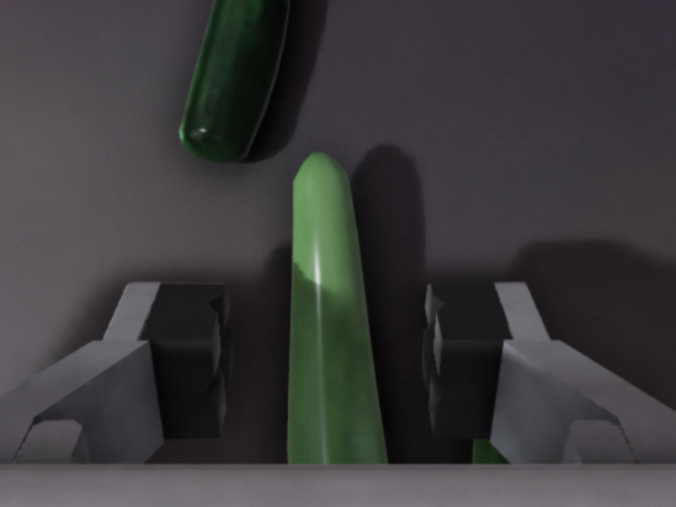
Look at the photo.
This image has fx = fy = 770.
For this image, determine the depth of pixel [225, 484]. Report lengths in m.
Around 0.068 m.
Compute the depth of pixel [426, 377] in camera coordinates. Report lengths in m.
Around 0.119 m.
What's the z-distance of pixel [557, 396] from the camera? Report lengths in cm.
Around 9.5 cm.
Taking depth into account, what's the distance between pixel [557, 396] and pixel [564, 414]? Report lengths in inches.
Around 0.1 in.
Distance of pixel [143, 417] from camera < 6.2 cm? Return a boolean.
False
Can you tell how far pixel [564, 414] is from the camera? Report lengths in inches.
Around 3.7 in.
